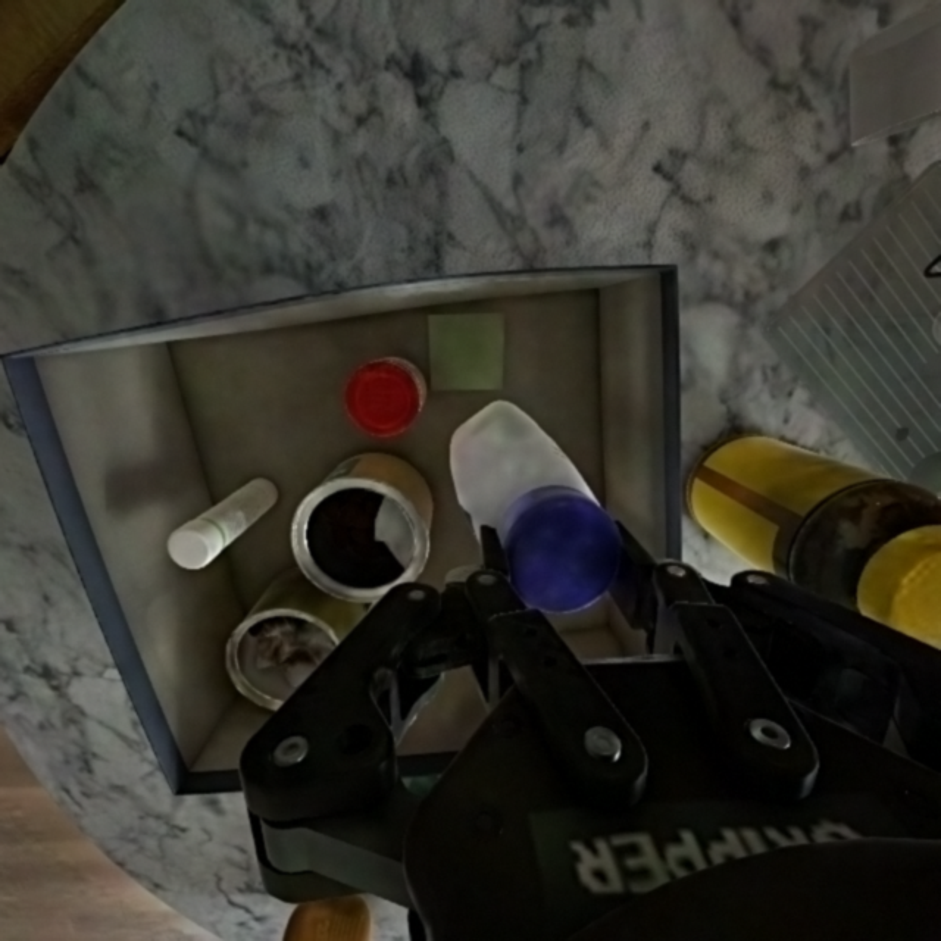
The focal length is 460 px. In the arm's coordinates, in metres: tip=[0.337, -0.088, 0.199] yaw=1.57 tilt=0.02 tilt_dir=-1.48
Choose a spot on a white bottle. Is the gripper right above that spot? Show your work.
White bottle: pixel (488, 463)
Going straight down, the gripper lands at: (513, 465)
Gap right in the image ≈ -0.021 m
Gap up in the image ≈ 0.029 m
Image right, in the arm's axes = (cos(yaw), sin(yaw)) = (cos(1.57), sin(1.57)) = (0.001, 1.000)
Image up, in the arm's axes = (-sin(yaw), cos(yaw)) = (-1.000, 0.001)
Move = gap right × image right + gap up × image up = -0.021 × (0.001, 1.000) + 0.029 × (-1.000, 0.001) = (-0.029, -0.021) m
Target = tip + move = (0.337, -0.088) + (-0.029, -0.021) = (0.308, -0.109) m
Length of the move = √((-0.029)² + (-0.021)²) = 0.036 m
Lined up (within 0.02 m)? 0.036 ≥ 0.02, so no
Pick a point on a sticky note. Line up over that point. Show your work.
Sticky note: pixel (459, 349)
Going straight down, the gripper lands at: (513, 465)
Gap right in the image ≈ -0.031 m
Gap up in the image ≈ 0.067 m
Image right, in the arm's axes = (cos(yaw), sin(yaw)) = (cos(1.57), sin(1.57)) = (0.001, 1.000)
Image up, in the arm's axes = (-sin(yaw), cos(yaw)) = (-1.000, 0.001)
Move = gap right × image right + gap up × image up = -0.031 × (0.001, 1.000) + 0.067 × (-1.000, 0.001) = (-0.067, -0.031) m
Target = tip + move = (0.337, -0.088) + (-0.067, -0.031) = (0.270, -0.119) m
Length of the move = √((-0.067)² + (-0.031)²) = 0.074 m
Lined up to begin with (within 0.02 m)? 0.074 ≥ 0.02, so no
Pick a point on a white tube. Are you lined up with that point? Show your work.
White tube: pixel (258, 490)
Going straight down, the gripper lands at: (513, 465)
Gap right in the image ≈ -0.174 m
Gap up in the image ≈ -0.026 m
Image right, in the arm's axes = (cos(yaw), sin(yaw)) = (cos(1.57), sin(1.57)) = (0.001, 1.000)
Image up, in the arm's axes = (-sin(yaw), cos(yaw)) = (-1.000, 0.001)
Move = gap right × image right + gap up × image up = -0.174 × (0.001, 1.000) + (-0.026) × (-1.000, 0.001) = (0.026, -0.174) m
Target = tip + move = (0.337, -0.088) + (0.026, -0.174) = (0.363, -0.262) m
Length of the move = √(0.026² + (-0.174)²) = 0.176 m
Lined up (within 0.02 m)? 0.176 ≥ 0.02, so no
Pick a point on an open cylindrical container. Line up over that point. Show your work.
Open cylindrical container: pixel (341, 546)
Going straight down, the gripper lands at: (513, 465)
Gap right in the image ≈ -0.120 m
Gap up in the image ≈ -0.071 m
Image right, in the arm's axes = (cos(yaw), sin(yaw)) = (cos(1.57), sin(1.57)) = (0.001, 1.000)
Image up, in the arm's axes = (-sin(yaw), cos(yaw)) = (-1.000, 0.001)
Move = gap right × image right + gap up × image up = -0.120 × (0.001, 1.000) + (-0.071) × (-1.000, 0.001) = (0.071, -0.120) m
Target = tip + move = (0.337, -0.088) + (0.071, -0.120) = (0.408, -0.208) m
Length of the move = √(0.071² + (-0.120)²) = 0.139 m
Lined up to begin with (within 0.02 m)? 0.139 ≥ 0.02, so no
